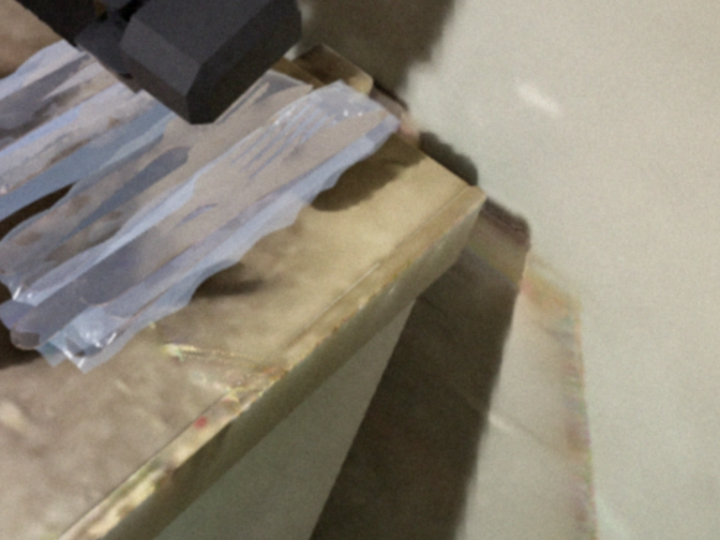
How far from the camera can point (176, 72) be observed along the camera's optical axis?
411 mm

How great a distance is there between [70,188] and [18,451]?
137 millimetres

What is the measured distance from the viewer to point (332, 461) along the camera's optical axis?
72.1cm

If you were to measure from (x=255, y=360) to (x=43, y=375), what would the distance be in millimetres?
85

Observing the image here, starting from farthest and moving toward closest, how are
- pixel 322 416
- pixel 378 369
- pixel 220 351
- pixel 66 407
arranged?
pixel 378 369 > pixel 322 416 > pixel 220 351 > pixel 66 407

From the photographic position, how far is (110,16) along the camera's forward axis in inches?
17.61

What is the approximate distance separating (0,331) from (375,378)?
0.262 m

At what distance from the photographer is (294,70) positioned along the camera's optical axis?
2.001 ft

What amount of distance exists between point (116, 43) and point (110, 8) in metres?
0.017

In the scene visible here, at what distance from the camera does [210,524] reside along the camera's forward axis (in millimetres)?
562

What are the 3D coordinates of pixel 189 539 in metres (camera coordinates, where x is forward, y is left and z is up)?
(0.546, 0.080, -0.126)

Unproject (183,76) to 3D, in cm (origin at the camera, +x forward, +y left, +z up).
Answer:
(41.0, 6.2, 6.8)

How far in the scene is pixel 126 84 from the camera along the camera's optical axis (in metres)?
0.493

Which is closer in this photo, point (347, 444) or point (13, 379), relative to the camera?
point (13, 379)

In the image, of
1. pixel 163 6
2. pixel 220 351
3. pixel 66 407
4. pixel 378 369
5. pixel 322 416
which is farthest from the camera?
pixel 378 369

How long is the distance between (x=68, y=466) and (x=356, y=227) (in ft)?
0.598

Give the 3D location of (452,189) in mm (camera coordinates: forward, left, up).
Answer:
(580, -46, 40)

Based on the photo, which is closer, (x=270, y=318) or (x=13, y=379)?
(x=13, y=379)

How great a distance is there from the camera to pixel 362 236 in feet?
1.783

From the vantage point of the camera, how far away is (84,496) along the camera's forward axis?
0.423 metres

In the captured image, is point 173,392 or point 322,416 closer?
point 173,392

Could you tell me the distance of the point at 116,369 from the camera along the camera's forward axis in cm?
46.2
